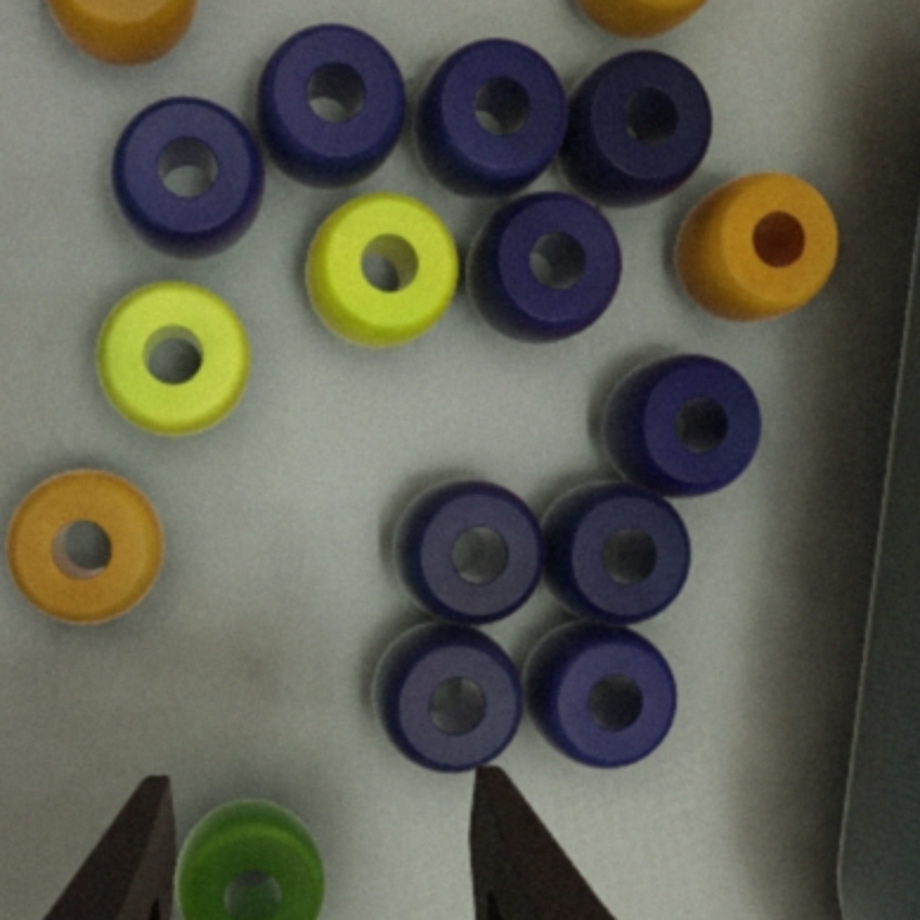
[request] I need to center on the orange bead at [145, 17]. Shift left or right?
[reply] Left.
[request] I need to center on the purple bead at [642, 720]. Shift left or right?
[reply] Right.
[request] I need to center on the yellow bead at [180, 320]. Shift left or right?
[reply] Left.
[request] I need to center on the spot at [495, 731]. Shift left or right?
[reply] Right.
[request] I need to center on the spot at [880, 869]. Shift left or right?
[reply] Right.
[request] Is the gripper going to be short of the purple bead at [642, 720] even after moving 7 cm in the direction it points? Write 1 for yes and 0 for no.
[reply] 0
